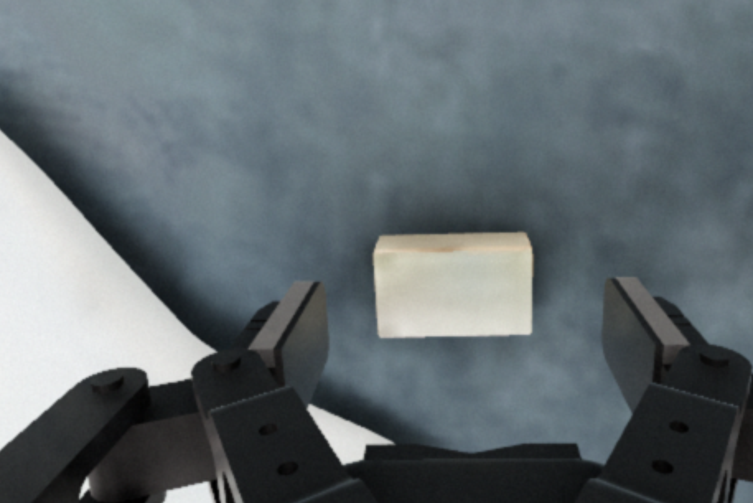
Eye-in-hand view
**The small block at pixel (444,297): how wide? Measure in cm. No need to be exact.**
About 3 centimeters across.

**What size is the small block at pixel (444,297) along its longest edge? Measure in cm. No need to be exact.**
4 centimeters, roughly.

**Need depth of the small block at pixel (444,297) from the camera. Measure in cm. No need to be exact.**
It's about 15 centimeters away.

